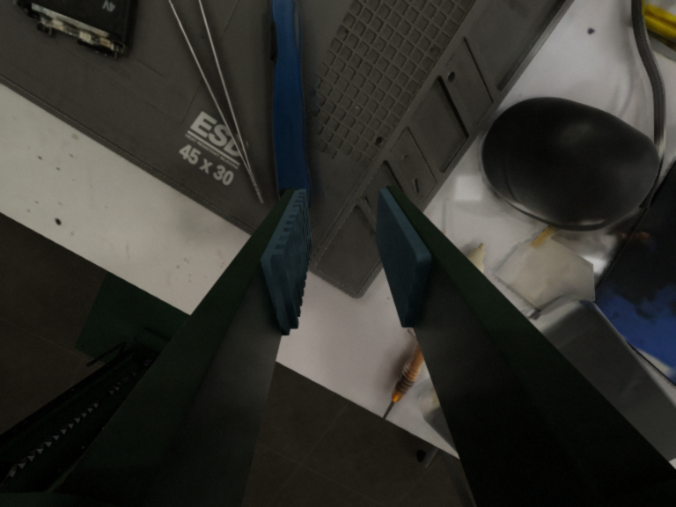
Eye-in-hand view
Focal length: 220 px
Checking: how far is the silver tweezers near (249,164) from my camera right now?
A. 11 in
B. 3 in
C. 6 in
C
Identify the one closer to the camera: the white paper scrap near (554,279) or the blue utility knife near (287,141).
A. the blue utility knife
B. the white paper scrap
A
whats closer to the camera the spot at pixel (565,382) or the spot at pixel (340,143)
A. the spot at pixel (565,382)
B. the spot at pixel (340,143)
A
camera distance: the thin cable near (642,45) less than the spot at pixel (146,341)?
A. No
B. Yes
B
